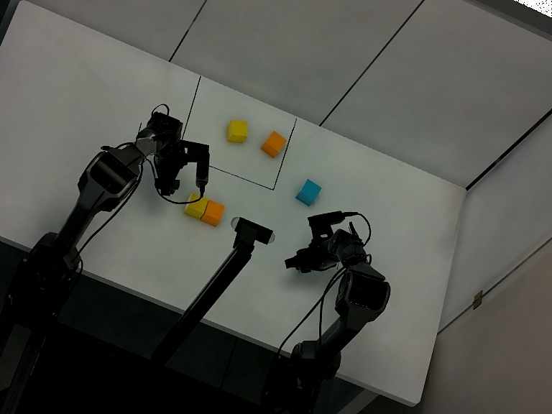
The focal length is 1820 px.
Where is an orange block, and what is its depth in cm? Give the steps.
Pixel: (215, 213)
Edges: (208, 224), (217, 202)
Apparent size = √((217 − 208)² + (224 − 202)²) = 24 px
True size ≈ 5.5 cm
Distance = focal length × true size / apparent size = 1820 × 5.5 / 24 = 417.1 cm
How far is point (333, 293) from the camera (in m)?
4.277
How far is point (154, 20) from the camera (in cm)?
424.9
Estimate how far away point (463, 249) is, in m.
4.369
